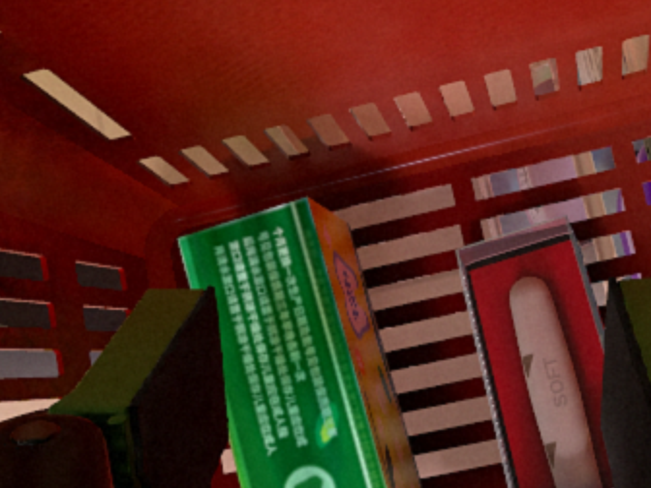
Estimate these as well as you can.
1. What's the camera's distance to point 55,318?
approx. 302 mm
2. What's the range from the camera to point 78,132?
approx. 294 mm
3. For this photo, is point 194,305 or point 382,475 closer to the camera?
point 194,305
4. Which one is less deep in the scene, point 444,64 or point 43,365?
point 444,64
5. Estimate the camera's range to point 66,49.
approx. 251 mm
